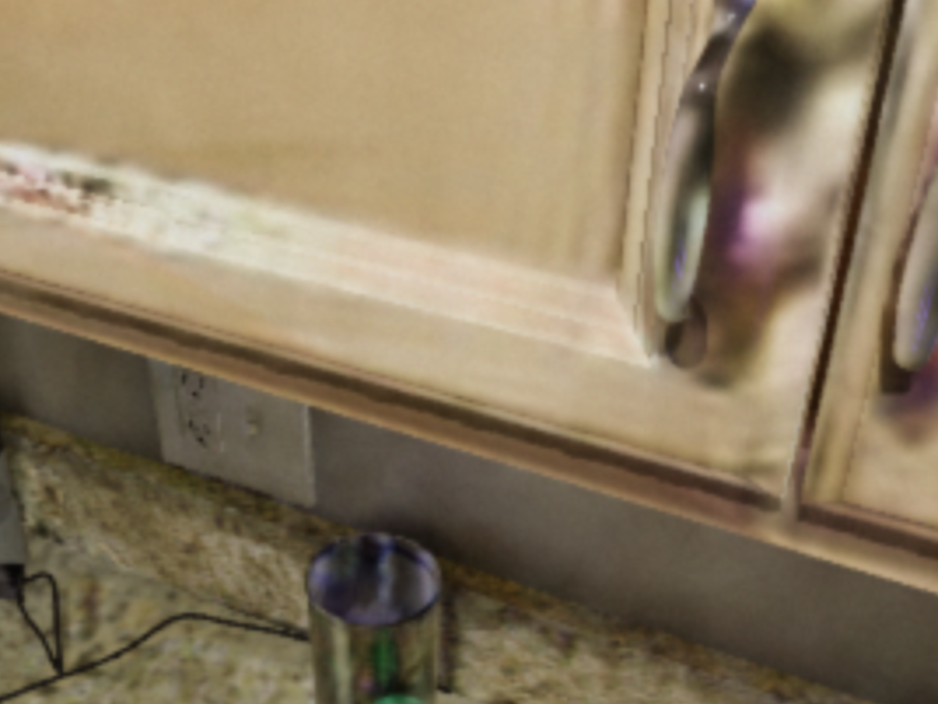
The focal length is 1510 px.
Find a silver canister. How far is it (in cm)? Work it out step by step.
Location: (386, 586)
Edge pixels: (312, 653), (437, 653)
Span in pixels = 437 − 312 = 125 px
Actual span ≈ 7.8 cm
Distance = focal length × actual span ÷ span in pixels = 1510 × 7.8 ÷ 125 = 94.2 cm
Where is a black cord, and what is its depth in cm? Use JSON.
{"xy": [1, 583], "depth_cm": 113.8}
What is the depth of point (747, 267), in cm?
39.1
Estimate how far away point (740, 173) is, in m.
0.377
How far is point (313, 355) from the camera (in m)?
0.491
